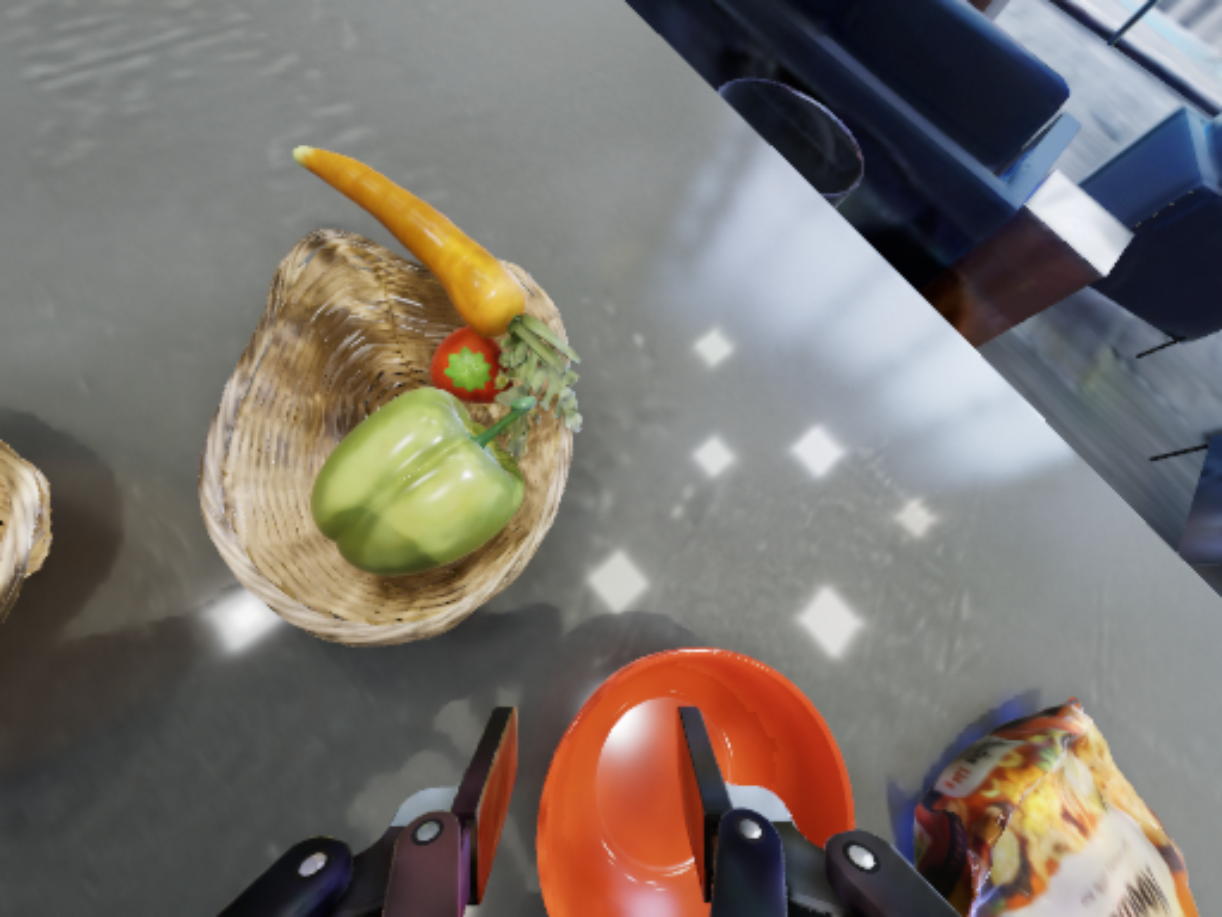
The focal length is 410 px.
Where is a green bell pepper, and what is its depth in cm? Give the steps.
Pixel: (395, 502)
Opposite edges: (411, 574), (429, 387)
Size in the image = sqrt((429 - 411)^2 + (574 - 387)^2) = 188 px
Physical size ≈ 8.3 cm
Distance from the camera = focal length * physical size / size in the image = 410 * 8.3 / 188 = 18.1 cm
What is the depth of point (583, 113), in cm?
40.4
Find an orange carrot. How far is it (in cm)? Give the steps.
Pixel: (495, 287)
Opposite edges: (357, 160), (579, 428)
Size in the image = sqrt((579 - 357)^2 + (428 - 160)^2) = 348 px
Physical size ≈ 18.5 cm
Distance from the camera = focal length * physical size / size in the image = 410 * 18.5 / 348 = 21.8 cm
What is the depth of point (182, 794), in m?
0.181
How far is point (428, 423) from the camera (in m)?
0.172
